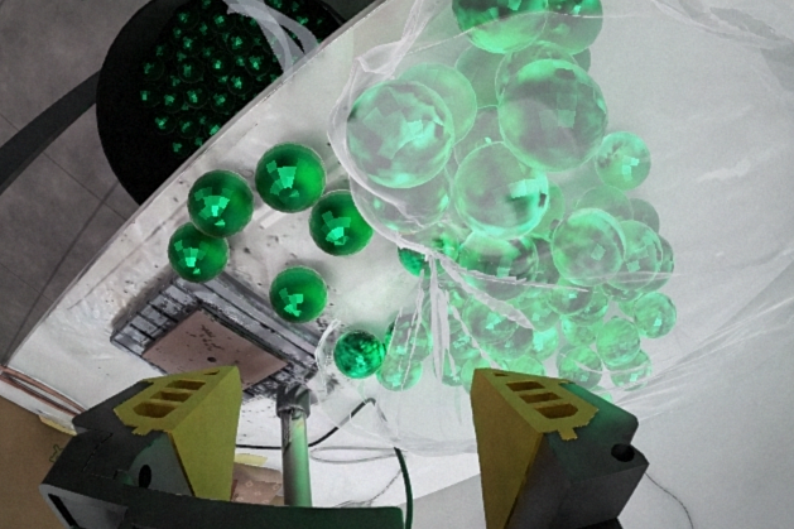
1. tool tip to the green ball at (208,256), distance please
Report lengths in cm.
20.4 cm
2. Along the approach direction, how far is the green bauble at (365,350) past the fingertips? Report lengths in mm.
227 mm
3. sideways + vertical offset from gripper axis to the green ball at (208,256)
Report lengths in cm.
11.1 cm to the left, 1.8 cm down
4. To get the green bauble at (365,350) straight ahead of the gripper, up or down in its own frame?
Down
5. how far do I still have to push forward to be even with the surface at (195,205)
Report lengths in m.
0.155 m
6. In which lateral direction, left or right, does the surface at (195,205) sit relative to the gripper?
Left
